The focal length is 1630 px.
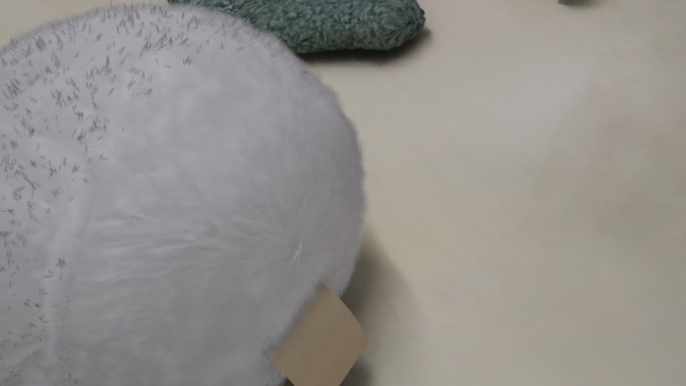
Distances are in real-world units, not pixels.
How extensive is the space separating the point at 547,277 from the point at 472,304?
0.084 ft

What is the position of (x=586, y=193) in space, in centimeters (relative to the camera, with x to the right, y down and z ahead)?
(8.3, 0.0, 55.3)

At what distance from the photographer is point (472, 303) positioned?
1.712 ft

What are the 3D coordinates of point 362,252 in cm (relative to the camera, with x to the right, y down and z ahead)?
(0.7, 2.0, 56.1)

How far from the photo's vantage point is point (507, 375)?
19.26 inches

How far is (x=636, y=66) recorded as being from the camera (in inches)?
23.97

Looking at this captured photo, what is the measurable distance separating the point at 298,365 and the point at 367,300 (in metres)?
0.071

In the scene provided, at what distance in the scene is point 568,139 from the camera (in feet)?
1.909

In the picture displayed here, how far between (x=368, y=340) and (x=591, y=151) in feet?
0.371

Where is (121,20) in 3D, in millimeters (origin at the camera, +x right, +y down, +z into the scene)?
(-66, -51, 486)

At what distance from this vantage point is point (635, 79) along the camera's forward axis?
60.2 centimetres

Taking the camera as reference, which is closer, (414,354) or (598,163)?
(414,354)

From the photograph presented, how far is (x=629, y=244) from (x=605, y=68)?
0.361 feet

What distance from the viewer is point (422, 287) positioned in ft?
1.758

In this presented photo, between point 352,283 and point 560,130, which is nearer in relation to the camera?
point 352,283

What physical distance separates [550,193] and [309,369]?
128 millimetres

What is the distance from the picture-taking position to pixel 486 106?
0.615 meters

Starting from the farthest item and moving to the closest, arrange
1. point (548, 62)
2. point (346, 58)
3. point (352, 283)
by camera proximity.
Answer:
point (346, 58) > point (548, 62) > point (352, 283)

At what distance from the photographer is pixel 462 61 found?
647 millimetres

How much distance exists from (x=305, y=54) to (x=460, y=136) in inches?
4.34

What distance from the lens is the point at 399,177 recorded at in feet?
1.943

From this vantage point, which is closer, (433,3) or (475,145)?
(475,145)

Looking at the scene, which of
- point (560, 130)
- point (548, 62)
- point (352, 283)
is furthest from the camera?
point (548, 62)
